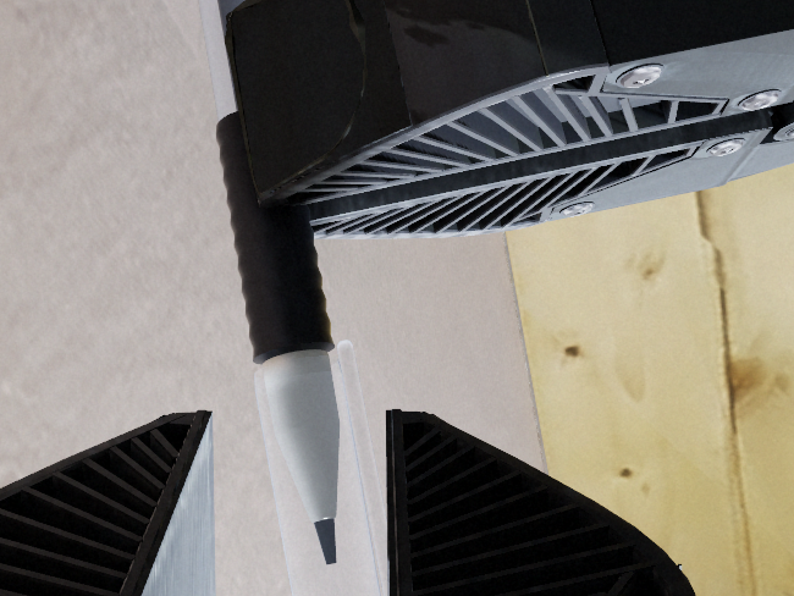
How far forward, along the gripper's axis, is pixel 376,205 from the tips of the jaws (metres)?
~0.026 metres

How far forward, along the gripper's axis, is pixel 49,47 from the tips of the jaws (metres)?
~0.094 metres

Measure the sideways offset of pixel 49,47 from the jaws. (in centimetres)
5.8 centimetres to the left

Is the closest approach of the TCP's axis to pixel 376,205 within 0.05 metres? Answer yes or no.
yes

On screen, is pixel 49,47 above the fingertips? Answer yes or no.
yes

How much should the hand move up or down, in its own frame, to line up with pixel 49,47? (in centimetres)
4.7 centimetres up

